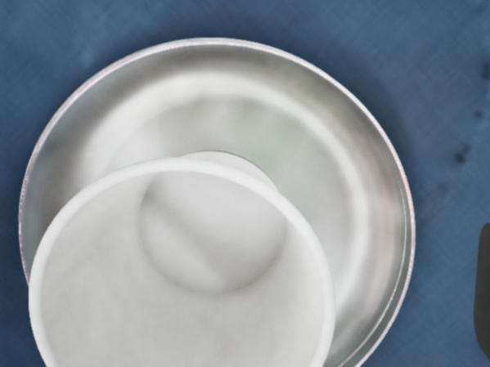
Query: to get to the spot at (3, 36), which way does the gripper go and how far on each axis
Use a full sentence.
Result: Travel 86 mm to the left, 41 mm up and 120 mm forward.
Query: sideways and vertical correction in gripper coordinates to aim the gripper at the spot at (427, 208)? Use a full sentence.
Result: The gripper should go 68 mm to the right and 23 mm down.
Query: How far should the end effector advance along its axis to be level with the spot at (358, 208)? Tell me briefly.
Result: Looks like 113 mm.
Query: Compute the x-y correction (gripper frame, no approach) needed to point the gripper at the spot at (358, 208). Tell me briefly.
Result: You'd move 41 mm to the right and 20 mm down.
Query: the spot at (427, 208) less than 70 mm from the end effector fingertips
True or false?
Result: False
